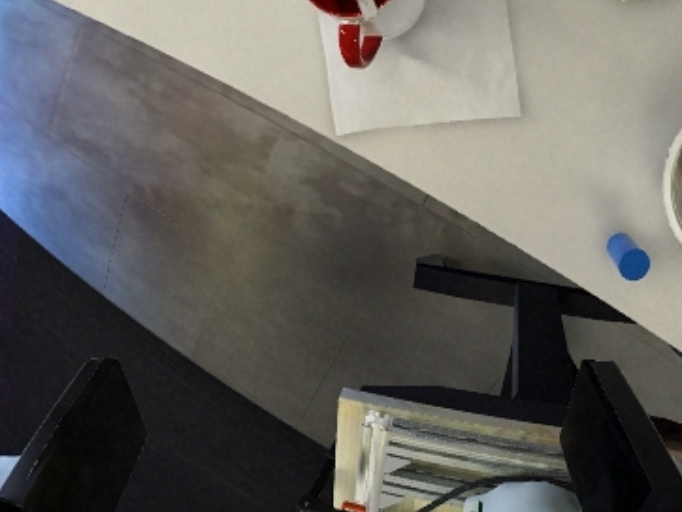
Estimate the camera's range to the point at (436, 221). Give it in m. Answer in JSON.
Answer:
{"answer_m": 1.36}
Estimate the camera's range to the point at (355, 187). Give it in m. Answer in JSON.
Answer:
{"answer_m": 1.41}
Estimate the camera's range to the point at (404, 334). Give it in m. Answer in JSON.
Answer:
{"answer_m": 1.49}
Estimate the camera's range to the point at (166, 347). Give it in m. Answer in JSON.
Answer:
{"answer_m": 1.82}
